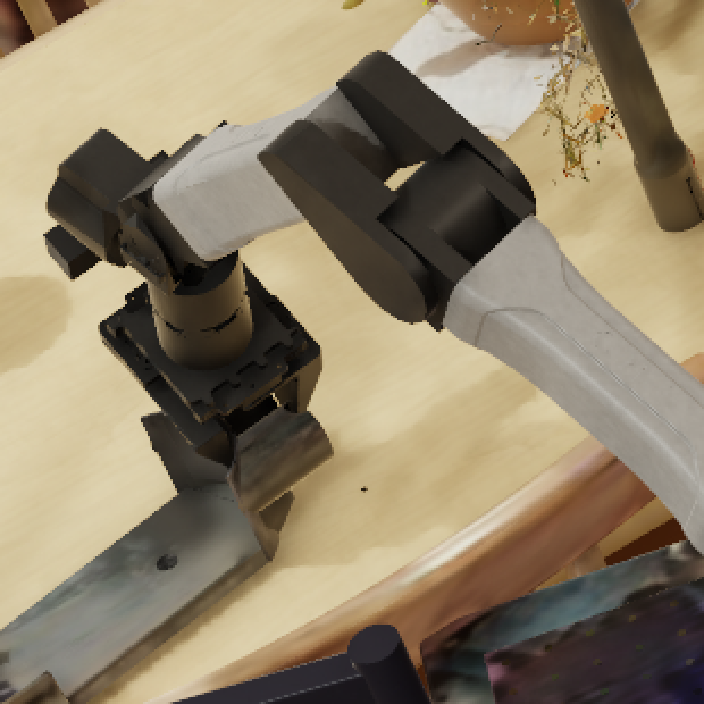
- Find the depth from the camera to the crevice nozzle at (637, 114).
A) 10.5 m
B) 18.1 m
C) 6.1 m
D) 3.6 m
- D) 3.6 m
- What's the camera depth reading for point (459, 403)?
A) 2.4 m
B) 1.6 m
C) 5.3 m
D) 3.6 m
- D) 3.6 m
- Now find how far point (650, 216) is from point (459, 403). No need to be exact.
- 0.2 m
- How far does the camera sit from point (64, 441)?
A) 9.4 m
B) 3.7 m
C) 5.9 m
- B) 3.7 m
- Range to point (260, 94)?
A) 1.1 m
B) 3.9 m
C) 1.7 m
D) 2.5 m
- B) 3.9 m
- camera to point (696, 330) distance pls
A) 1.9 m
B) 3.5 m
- B) 3.5 m
